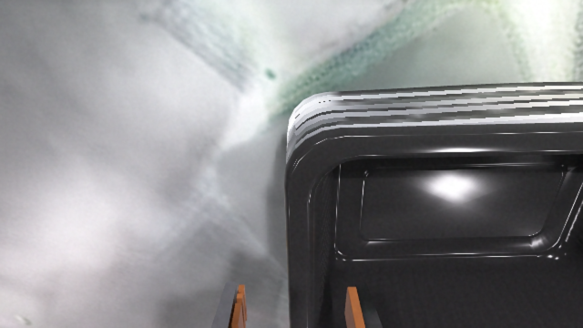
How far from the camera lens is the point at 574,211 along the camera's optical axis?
0.181 metres

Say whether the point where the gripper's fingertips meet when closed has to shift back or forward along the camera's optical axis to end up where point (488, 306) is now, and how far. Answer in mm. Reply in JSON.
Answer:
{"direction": "forward", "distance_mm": 52}

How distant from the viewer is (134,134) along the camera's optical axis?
0.223 metres

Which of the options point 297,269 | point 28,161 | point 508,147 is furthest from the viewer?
point 28,161

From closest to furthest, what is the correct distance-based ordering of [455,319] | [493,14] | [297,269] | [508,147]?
[508,147] < [297,269] < [455,319] < [493,14]

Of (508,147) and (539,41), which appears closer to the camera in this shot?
(508,147)

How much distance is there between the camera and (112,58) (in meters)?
0.202

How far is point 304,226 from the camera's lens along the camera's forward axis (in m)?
0.117

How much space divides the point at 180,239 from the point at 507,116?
232 mm

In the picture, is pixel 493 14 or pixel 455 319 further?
pixel 493 14

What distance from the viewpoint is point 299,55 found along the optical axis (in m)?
0.200

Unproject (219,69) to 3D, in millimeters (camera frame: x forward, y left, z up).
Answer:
(204, 45, 59)

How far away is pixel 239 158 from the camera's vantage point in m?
0.230

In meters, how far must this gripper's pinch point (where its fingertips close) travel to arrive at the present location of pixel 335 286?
0.068

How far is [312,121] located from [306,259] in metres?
0.053

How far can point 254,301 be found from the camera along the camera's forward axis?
289 millimetres

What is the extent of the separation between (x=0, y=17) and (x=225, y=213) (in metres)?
0.182

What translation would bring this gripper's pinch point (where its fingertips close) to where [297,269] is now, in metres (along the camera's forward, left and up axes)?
(0.005, -0.001, 0.009)

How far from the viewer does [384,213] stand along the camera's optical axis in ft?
0.588

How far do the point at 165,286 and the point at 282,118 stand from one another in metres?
0.182

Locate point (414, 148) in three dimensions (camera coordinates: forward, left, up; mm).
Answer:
(104, -39, 5)

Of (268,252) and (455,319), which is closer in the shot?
(455,319)

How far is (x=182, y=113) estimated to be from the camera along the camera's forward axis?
216 mm

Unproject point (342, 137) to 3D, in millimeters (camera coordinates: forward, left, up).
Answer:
(103, -16, 8)

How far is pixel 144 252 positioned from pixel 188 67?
156mm

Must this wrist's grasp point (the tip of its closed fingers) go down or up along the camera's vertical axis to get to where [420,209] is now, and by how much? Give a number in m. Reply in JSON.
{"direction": "up", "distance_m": 0.025}

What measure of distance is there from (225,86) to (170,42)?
40 millimetres
